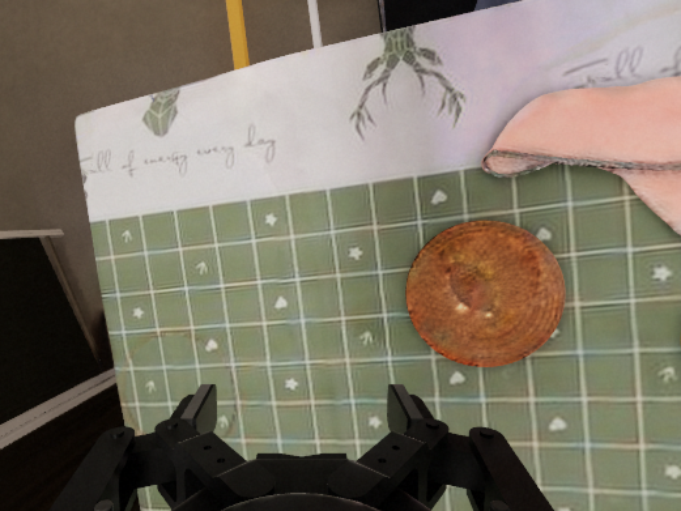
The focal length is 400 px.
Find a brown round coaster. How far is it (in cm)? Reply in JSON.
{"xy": [475, 284], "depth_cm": 42.3}
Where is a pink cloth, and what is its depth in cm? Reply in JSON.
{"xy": [621, 133], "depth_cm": 37.0}
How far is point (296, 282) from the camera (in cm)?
47.5
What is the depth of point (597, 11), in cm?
37.8
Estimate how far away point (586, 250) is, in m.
0.400
